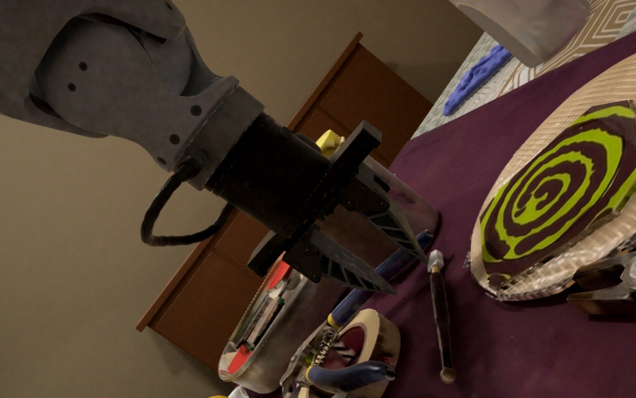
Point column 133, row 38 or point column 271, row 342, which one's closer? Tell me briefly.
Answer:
Point column 133, row 38, it seems.
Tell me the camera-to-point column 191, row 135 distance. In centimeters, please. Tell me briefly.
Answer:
Its depth is about 33.9 cm.
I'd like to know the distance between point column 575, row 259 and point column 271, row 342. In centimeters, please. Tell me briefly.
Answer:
It comes to 36.7 cm.
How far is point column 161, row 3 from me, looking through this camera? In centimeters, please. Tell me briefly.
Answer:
Point column 161, row 3 sits about 33.5 cm away.
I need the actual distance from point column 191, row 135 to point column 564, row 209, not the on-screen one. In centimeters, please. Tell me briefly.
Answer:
That's roughly 23.4 cm.
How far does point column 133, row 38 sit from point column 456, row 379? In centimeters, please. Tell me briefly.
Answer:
Roughly 28.6 cm in a straight line.
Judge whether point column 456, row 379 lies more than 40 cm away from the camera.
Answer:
No
